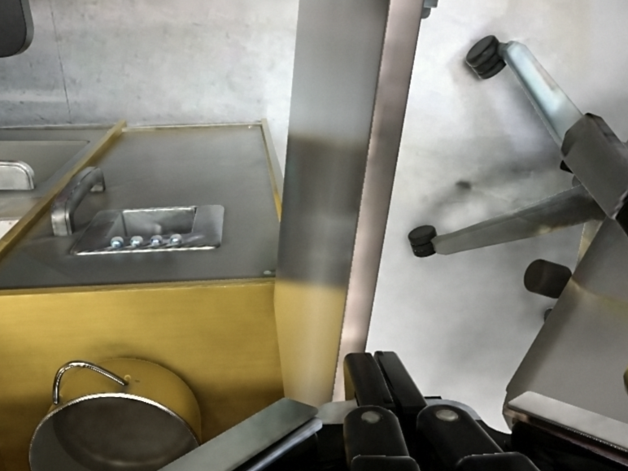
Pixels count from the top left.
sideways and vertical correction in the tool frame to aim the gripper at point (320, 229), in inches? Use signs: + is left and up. (+0.3, +1.2)
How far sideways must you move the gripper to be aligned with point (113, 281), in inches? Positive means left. +6.0
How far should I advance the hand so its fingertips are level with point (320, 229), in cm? 7.1
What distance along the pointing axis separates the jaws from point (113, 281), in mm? 296
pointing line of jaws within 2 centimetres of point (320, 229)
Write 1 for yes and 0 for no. 0
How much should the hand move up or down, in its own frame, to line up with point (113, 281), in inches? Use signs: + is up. -2.0
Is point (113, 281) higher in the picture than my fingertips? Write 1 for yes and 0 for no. 1
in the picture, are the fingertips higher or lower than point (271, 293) lower
